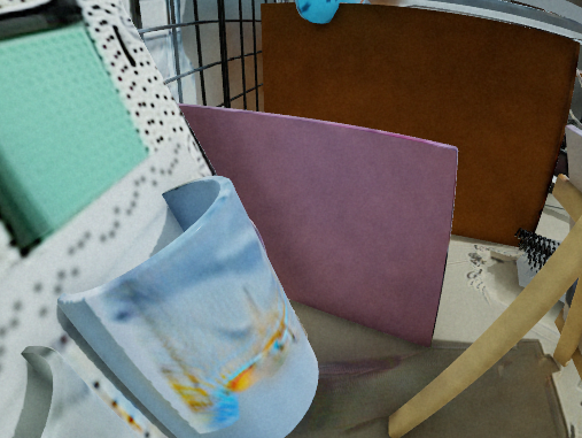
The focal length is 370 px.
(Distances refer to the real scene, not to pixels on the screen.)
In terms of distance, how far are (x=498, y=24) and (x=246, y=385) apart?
34.9 cm

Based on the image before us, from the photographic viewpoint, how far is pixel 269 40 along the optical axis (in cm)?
35.0

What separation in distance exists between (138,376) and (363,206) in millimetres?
152

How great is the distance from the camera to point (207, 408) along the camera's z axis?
11.2 centimetres

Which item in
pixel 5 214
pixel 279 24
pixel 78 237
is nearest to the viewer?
pixel 5 214

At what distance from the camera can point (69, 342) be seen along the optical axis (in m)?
0.099

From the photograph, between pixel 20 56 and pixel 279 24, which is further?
pixel 279 24

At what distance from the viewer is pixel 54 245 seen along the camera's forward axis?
0.104 m

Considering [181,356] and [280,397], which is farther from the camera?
[280,397]

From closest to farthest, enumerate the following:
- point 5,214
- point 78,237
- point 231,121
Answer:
point 5,214 < point 78,237 < point 231,121

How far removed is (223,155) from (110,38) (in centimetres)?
11.3

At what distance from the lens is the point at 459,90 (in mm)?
314

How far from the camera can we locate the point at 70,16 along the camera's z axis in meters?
0.125

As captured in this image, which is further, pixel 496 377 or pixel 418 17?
pixel 418 17

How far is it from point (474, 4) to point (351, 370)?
29.8 centimetres

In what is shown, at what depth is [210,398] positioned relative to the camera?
0.111m

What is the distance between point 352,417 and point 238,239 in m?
0.161

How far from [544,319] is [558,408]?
97mm

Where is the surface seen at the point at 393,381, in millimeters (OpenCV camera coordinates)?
(72, 111, 232)

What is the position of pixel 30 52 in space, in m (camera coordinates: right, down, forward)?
(-0.097, -0.065, 0.105)

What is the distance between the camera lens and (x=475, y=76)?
0.990 ft

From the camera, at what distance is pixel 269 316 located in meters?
0.125

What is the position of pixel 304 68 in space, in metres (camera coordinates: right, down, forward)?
(0.016, -0.153, 0.354)
